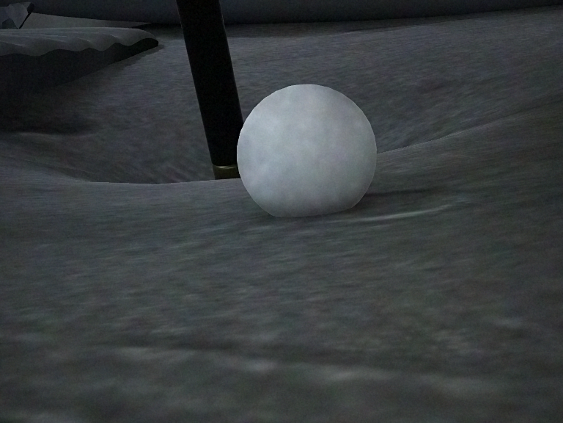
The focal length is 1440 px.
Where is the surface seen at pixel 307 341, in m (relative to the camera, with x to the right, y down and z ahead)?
(0.005, 0.026, 0.290)

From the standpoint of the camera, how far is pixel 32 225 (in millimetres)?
474

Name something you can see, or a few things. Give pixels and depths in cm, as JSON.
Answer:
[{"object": "white ball", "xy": [314, 139], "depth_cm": 42.7}]

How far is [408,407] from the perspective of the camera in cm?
24.6

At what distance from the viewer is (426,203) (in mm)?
430

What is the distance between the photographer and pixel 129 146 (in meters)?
0.79

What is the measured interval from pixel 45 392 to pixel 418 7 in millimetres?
930

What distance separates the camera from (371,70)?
2.909 ft

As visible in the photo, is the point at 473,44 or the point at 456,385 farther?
the point at 473,44

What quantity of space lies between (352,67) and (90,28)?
0.900 feet

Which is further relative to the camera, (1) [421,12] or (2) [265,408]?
(1) [421,12]

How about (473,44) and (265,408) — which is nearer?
(265,408)

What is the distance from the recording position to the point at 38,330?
32.1 centimetres

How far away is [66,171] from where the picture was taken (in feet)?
2.33

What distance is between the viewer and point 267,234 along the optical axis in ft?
1.35

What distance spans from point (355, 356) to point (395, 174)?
9.23 inches

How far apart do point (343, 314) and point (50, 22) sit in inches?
55.12

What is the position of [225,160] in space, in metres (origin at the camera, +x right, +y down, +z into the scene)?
(-0.028, -0.025, 0.712)
